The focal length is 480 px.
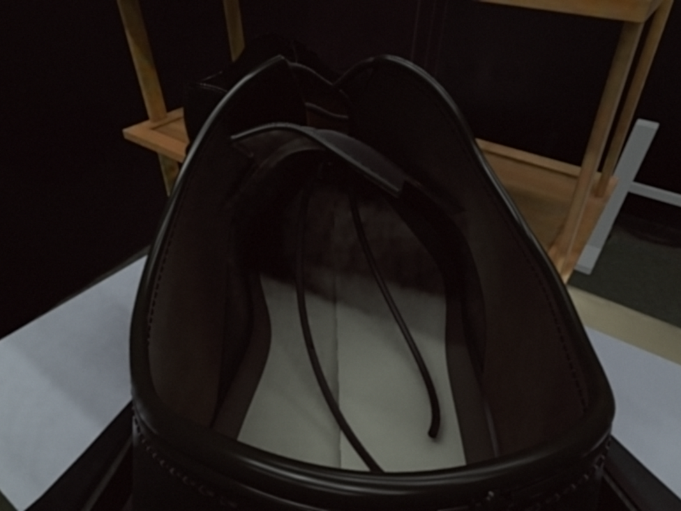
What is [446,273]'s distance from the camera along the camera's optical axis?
21.4 centimetres

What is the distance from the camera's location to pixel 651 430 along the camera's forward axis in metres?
0.475

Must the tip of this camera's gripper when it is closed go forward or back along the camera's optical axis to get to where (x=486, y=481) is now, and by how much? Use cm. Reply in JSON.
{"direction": "back", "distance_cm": 7.0}

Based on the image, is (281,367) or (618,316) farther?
(618,316)

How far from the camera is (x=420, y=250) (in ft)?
0.780

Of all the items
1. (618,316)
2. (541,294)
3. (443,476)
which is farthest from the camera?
(618,316)

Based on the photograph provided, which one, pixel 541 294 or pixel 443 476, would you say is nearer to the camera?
pixel 443 476

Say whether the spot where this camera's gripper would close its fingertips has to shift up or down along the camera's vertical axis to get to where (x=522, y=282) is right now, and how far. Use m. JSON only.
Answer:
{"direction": "up", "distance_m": 0.026}

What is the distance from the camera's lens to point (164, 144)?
496 millimetres

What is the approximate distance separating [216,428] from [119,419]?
4.0cm

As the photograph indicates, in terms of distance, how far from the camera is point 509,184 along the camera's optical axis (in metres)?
0.455

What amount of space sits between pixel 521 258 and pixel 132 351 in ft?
0.276

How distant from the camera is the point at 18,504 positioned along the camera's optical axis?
0.387 metres

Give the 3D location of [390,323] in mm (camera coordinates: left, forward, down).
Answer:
(-18, 174, 25)

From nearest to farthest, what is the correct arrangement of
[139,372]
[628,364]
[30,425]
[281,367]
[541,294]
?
[139,372]
[541,294]
[281,367]
[30,425]
[628,364]

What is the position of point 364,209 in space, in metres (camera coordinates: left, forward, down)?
(-0.013, 0.269, -0.026)

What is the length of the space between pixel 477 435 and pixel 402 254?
0.123m

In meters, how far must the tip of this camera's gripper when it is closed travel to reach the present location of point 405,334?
0.041

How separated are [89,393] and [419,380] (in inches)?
17.56

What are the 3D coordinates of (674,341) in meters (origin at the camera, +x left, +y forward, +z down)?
(-0.409, 0.596, 0.105)

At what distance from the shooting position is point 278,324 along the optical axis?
0.179 metres

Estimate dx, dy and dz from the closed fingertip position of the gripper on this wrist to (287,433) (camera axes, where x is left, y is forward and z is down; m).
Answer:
(0.016, 0.020, 0.016)

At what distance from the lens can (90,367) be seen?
50.0 centimetres

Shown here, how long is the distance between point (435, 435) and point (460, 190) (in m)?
0.069

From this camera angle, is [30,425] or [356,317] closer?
[356,317]

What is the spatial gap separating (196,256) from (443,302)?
0.101m

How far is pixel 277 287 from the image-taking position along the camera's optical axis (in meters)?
0.208
